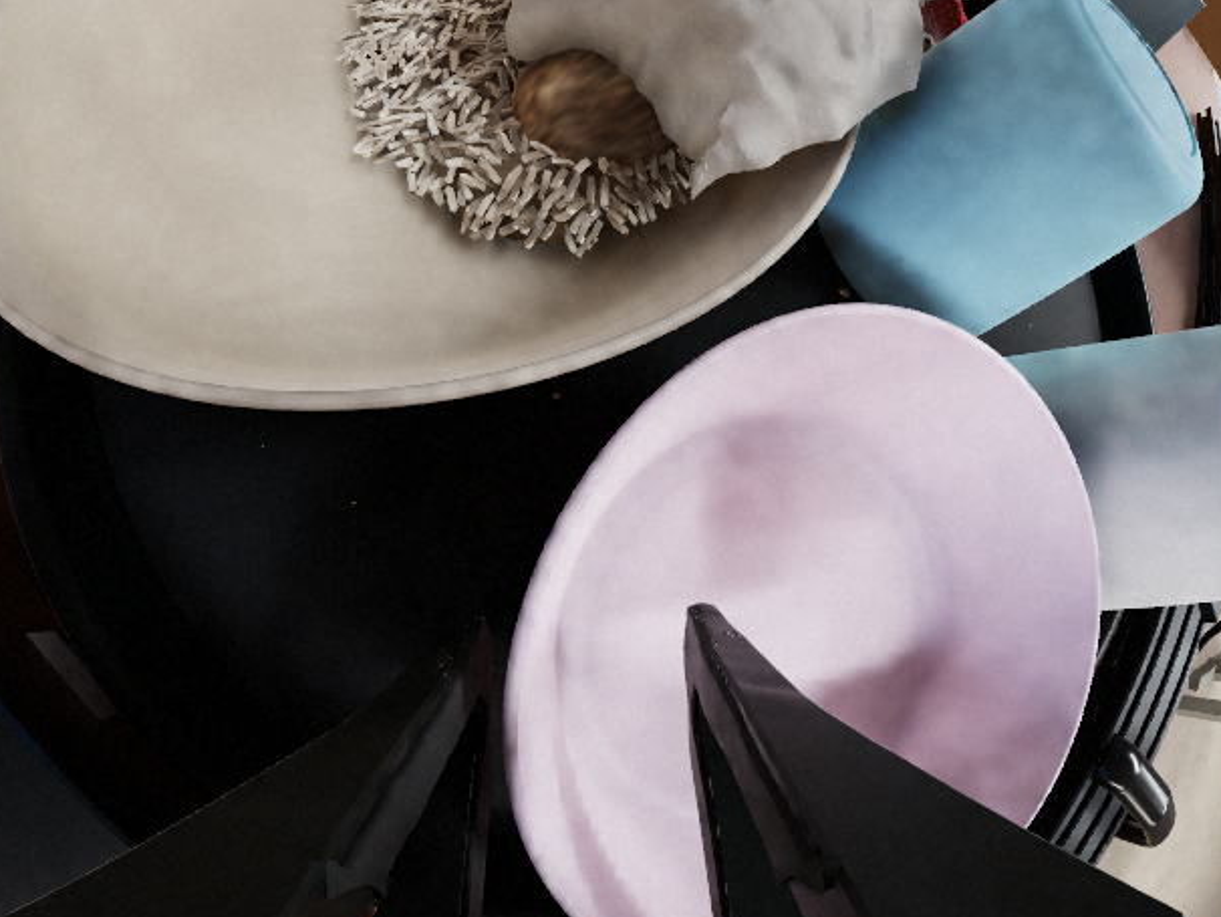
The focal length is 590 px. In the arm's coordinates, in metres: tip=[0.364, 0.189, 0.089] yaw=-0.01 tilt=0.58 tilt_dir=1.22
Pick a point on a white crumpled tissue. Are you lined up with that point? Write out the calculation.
White crumpled tissue: at (736, 13)
Where the gripper would land: (568, 622)
Offset right in the image ≈ 0.022 m
Offset up in the image ≈ 0.098 m
Image right, in the arm's axes = (cos(yaw), sin(yaw)) = (cos(-0.01), sin(-0.01)) = (1.000, -0.010)
Image up, in the arm's axes = (-sin(yaw), cos(yaw)) = (0.010, 1.000)
Move = offset right × image right + offset up × image up = 0.022 × (1.000, -0.010) + 0.098 × (0.010, 1.000) = (0.023, 0.098) m
Target = tip + move = (0.364, 0.189) + (0.023, 0.098) = (0.387, 0.287) m
Distance to move = √(0.023² + 0.098²) = 0.101 m
Lined up (within 0.02 m)? 0.101 ≥ 0.02, so no
